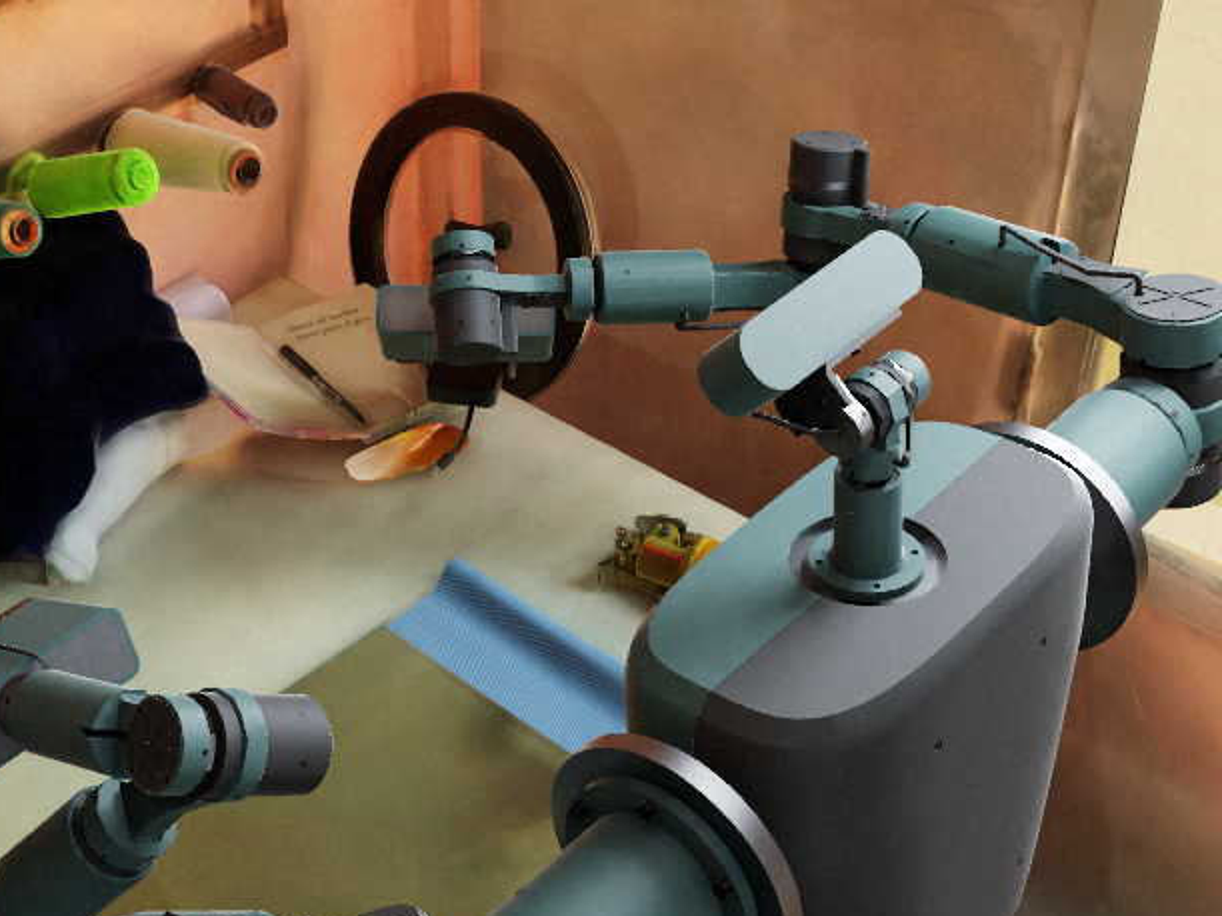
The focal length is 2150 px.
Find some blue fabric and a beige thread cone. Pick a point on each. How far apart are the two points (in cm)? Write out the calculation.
Blue fabric: at (551, 667), depth ≈ 176.6 cm
Beige thread cone: at (177, 149), depth ≈ 189.5 cm
Offset across the image ≈ 55.0 cm
Depth offset = 189.5 - 176.6 = 12.9 cm
Distance = √(offset across the image² + depth offset²) = √(55.0² + 12.9²) = 56.5 cm
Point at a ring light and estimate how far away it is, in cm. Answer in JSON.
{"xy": [565, 183], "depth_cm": 200.4}
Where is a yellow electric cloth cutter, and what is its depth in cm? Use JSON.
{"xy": [665, 545], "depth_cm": 182.5}
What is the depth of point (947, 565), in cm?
126.1
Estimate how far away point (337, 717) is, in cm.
172.6
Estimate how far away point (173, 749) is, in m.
1.073
